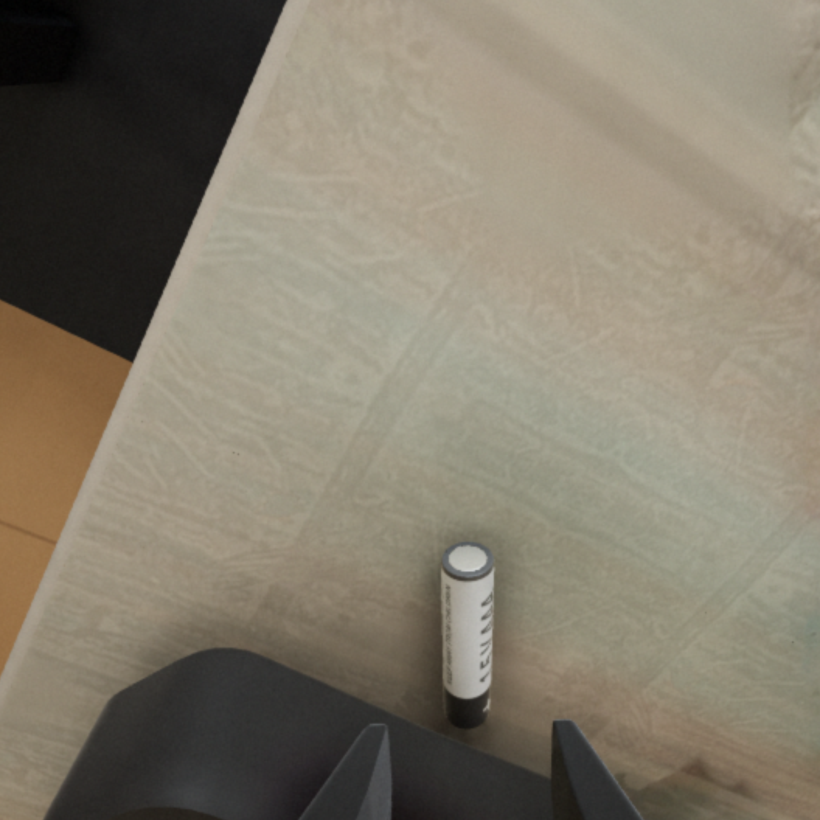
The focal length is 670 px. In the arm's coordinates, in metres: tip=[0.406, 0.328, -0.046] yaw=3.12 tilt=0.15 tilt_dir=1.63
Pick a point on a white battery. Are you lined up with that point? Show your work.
White battery: pixel (472, 626)
Spot straight below the gripper: (468, 607)
Offset right in the image ≈ 0.001 m
Offset up in the image ≈ -0.005 m
Image right, in the arm's axes = (cos(yaw), sin(yaw)) = (cos(3.12), sin(3.12)) = (-1.000, 0.022)
Image up, in the arm's axes = (-sin(yaw), cos(yaw)) = (-0.022, -1.000)
Move = offset right × image right + offset up × image up = 0.001 × (-1.000, 0.022) + (-0.005) × (-0.022, -1.000) = (-0.001, 0.005) m
New position = tip + move = (0.406, 0.328) + (-0.001, 0.005) = (0.405, 0.333) m
Length of the move = √((-0.001)² + 0.005²) = 0.005 m
Lined up (within 0.02 m)? 0.005 < 0.02, so yes
